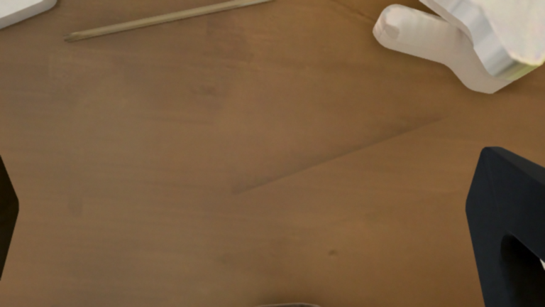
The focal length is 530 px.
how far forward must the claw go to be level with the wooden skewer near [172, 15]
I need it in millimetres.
About 175 mm along the axis.
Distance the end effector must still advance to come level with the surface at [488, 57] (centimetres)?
Still 13.6 cm.
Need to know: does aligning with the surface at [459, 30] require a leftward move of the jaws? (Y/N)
N.
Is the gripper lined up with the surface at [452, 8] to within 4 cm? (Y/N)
N.
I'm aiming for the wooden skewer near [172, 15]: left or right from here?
Left, judging by the image.
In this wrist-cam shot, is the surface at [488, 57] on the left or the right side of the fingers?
Right, that's it.
